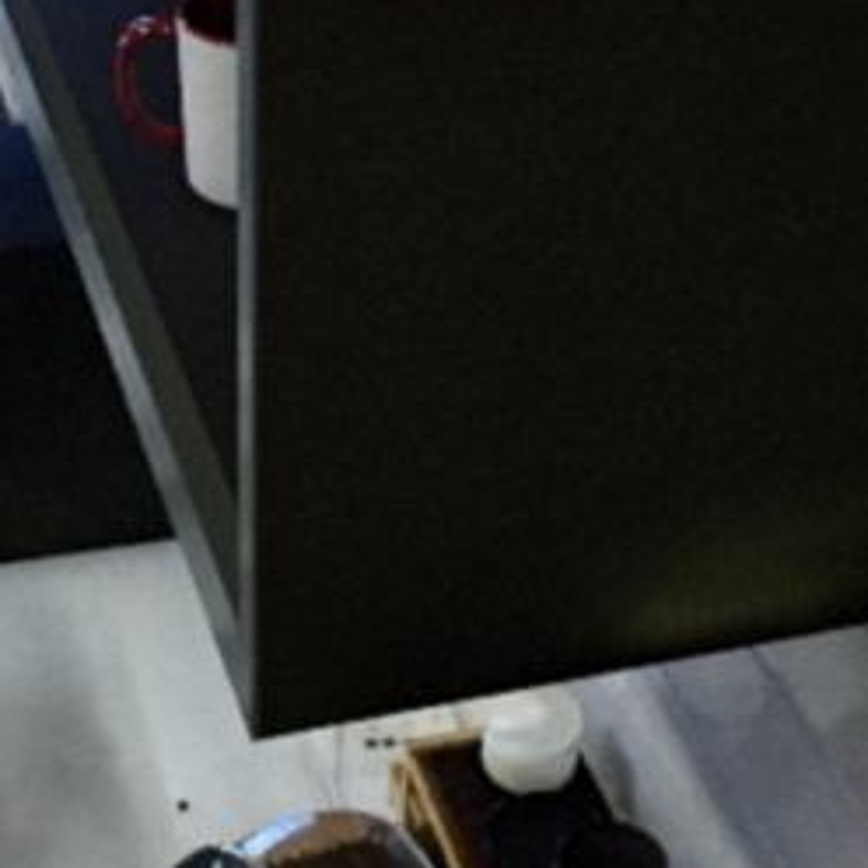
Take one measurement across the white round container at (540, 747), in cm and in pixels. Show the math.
Actual size ≈ 6.4 cm
Edge pixels: (483, 740), (581, 740)
Apparent size = 581 − 483 = 98 px
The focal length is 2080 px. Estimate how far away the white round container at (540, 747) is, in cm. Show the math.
Depth = focal length × actual size / apparent size = 2080 × 6.4 / 98 = 135.8 cm
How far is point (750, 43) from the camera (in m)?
0.705
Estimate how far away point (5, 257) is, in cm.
165.6
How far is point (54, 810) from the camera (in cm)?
163.4
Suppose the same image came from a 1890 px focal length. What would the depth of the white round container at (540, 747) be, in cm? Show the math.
Depth = focal length × actual size / apparent size = 1890 × 6.4 / 98 = 123.4 cm
